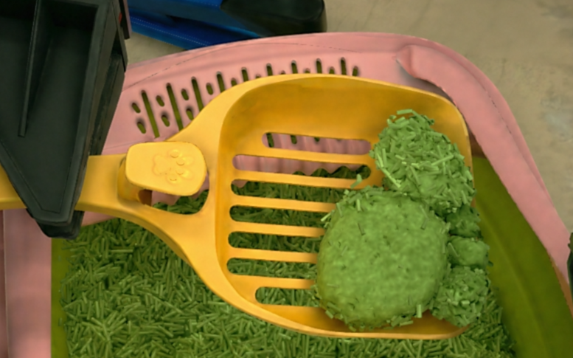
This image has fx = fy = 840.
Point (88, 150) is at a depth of 30.2 cm.
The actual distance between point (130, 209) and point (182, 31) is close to 27.2 cm.
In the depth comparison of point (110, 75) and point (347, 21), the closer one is point (110, 75).
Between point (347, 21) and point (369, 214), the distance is 28.2 cm.
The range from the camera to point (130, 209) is 30.1 cm.
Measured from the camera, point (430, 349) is 45.5 cm away.
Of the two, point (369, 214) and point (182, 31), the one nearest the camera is point (369, 214).
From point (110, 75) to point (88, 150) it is 4.2 cm.
